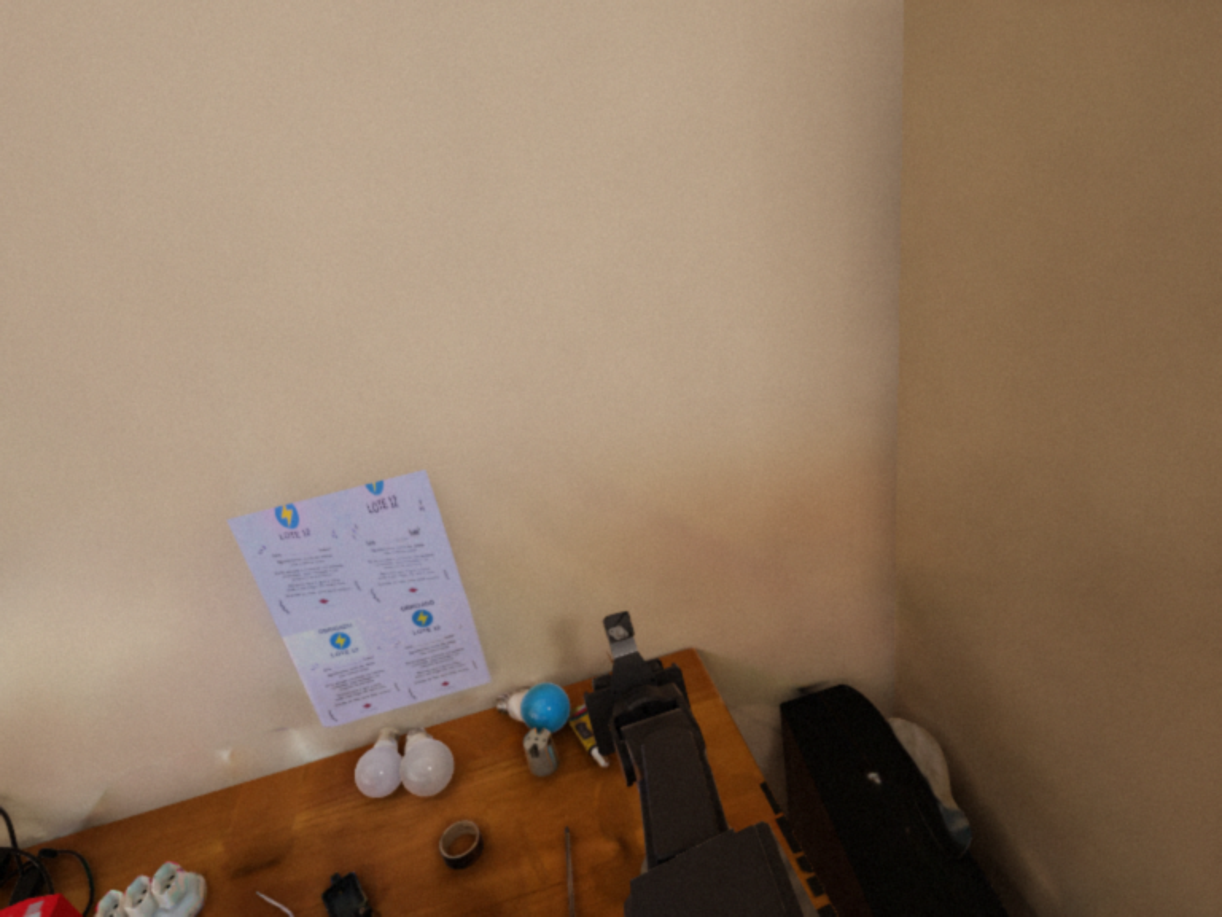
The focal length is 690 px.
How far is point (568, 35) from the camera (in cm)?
60.4
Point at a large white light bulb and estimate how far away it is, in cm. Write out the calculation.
Location: (430, 753)
Endpoints: (402, 758), (453, 768)
Span in the image = √((453 - 402)² + (768 - 758)²) = 52 px
Actual span ≈ 5.7 cm
Distance = focal length · actual span / span in the image = 690 · 5.7 / 52 = 75.6 cm
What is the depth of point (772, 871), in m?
0.38
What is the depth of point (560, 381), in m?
0.73
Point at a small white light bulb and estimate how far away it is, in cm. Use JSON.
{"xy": [382, 768], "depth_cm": 77.3}
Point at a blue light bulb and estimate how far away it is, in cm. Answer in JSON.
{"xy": [543, 707], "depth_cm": 80.6}
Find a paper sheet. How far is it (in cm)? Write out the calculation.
Location: (403, 604)
Endpoints: (276, 626), (457, 570)
Span in the image = √((457 - 276)² + (626 - 570)²) = 189 px
Actual span ≈ 20.7 cm
Distance = focal length · actual span / span in the image = 690 · 20.7 / 189 = 75.6 cm
